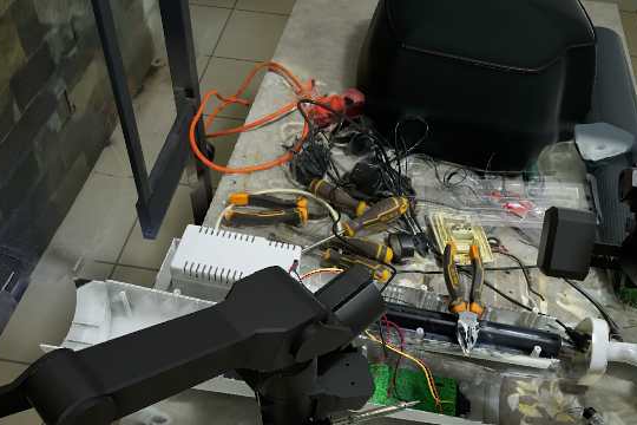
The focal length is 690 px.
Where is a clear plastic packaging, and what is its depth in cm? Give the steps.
Location: (551, 193)
Edge pixels: (432, 201), (588, 206)
Size in the image = √((588 − 432)² + (206 − 201)²) = 156 px
Real size ≈ 23.3 cm
Depth = focal length × real size / size in the image = 690 × 23.3 / 156 = 103.1 cm
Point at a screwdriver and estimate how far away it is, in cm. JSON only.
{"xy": [374, 218], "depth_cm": 100.7}
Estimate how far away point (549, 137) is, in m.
1.134
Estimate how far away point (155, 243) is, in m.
1.940
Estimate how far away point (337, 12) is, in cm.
145.2
